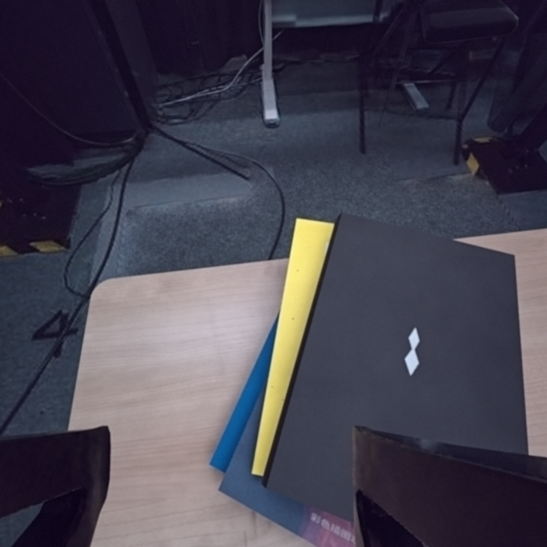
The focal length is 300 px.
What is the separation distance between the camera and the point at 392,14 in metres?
1.328

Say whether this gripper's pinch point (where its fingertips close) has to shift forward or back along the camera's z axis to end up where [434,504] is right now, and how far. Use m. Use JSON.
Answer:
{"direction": "back", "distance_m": 0.031}

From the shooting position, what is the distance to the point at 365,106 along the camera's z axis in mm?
1605

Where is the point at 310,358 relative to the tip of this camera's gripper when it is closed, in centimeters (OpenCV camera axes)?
(3.5, 2.1, 14.6)

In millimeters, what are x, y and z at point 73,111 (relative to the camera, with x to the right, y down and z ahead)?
(-837, -680, 1253)

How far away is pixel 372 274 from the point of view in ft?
0.779

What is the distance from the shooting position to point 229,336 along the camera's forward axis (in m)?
0.312

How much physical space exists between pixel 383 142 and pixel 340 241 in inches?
56.59

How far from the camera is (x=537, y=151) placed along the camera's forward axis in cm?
138.7

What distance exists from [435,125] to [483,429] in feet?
5.696

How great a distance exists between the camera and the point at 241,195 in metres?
1.289

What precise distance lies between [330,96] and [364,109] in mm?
206

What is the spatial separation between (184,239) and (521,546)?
1224 millimetres

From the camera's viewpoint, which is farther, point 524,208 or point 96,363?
point 524,208

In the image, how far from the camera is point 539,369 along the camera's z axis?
298 mm

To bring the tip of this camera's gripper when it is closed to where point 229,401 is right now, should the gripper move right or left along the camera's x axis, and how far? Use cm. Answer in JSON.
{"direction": "left", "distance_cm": 3.1}

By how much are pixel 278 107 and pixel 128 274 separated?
116.2 centimetres

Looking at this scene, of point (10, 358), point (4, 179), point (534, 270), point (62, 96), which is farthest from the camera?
point (62, 96)

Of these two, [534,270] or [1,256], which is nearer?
[534,270]

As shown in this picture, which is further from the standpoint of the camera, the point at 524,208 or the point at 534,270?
the point at 524,208

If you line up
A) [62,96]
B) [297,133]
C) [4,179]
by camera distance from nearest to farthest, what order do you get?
[4,179] < [62,96] < [297,133]

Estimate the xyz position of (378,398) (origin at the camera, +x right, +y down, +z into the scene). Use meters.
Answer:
(0.068, 0.081, 0.194)

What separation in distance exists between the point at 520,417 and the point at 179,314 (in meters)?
0.295

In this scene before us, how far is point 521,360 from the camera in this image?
20.6 centimetres

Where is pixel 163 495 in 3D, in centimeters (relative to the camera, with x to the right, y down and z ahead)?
(-9.1, 18.4, 24.7)

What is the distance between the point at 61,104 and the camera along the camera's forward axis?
1225 mm

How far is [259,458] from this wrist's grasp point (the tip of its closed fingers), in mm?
172
